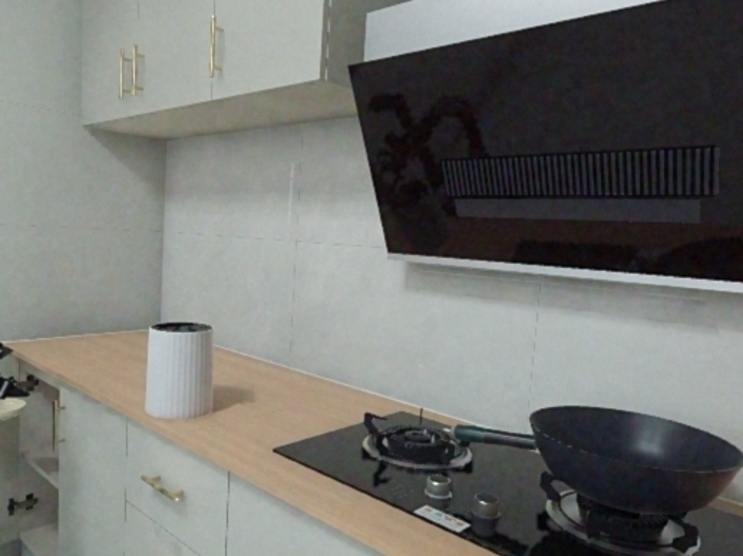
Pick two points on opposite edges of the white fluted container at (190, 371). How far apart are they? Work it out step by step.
Actual size: about 14.5 cm
Edges: (148, 369), (213, 372)
Size in the image = sqrt((213 - 148)^2 + (372 - 369)^2) = 65 px
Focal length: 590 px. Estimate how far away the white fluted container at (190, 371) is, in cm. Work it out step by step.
Depth = focal length * actual size / size in the image = 590 * 14.5 / 65 = 131.6 cm
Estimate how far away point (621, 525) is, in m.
0.870
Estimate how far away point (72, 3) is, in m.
2.019
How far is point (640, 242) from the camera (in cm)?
103.2
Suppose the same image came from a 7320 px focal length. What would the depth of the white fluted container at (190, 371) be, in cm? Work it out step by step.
Depth = focal length * actual size / size in the image = 7320 * 14.5 / 65 = 1632.9 cm
